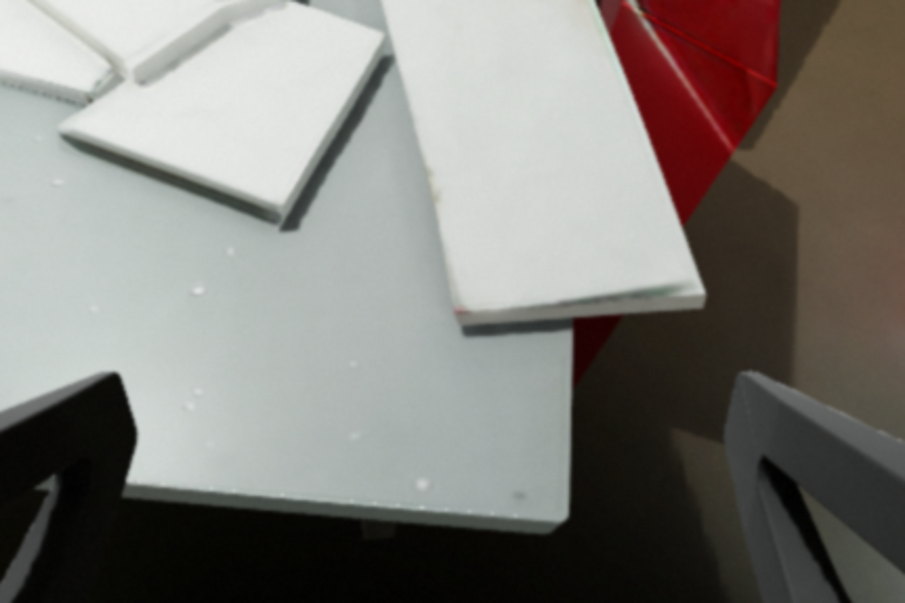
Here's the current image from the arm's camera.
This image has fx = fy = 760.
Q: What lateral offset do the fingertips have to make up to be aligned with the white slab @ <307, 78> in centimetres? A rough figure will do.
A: Around 7cm to the left.
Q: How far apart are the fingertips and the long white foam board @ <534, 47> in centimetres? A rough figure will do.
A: Estimated at 28cm.
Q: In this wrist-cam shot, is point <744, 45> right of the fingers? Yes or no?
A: yes
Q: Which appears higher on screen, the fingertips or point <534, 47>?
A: In the image, point <534, 47> appears higher than the fingertips.
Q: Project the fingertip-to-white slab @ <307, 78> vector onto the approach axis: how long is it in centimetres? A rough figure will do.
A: 24cm ahead.
